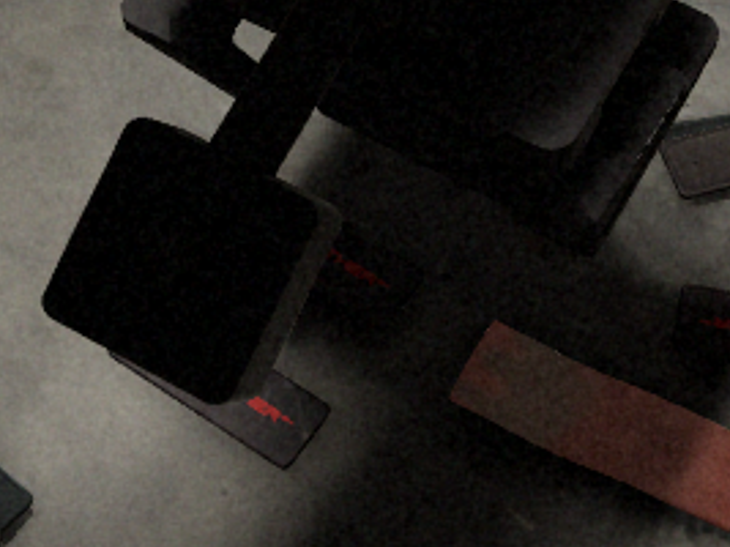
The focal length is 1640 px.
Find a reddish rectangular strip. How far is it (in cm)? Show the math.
Location: (652, 449)
Opposite edges: (588, 467), (627, 382)
Span in the image = √((627 − 588)² + (467 − 382)²) = 94 px
Physical span ≈ 2.8 cm
Distance = focal length × physical span / span in the image = 1640 × 2.8 / 94 = 48.9 cm
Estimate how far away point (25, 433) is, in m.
0.459
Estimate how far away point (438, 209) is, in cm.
50.1
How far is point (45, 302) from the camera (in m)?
0.305
